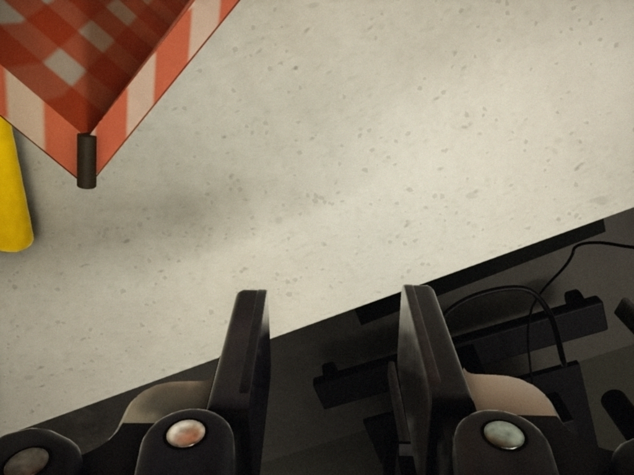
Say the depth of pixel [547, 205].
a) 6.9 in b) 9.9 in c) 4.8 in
a
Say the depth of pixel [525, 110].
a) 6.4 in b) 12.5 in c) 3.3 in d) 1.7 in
a
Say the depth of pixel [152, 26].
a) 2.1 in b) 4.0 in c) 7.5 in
b
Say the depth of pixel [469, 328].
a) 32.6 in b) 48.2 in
b
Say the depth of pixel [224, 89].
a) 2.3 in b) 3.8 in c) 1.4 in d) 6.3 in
d
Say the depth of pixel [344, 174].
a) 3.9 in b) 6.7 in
b
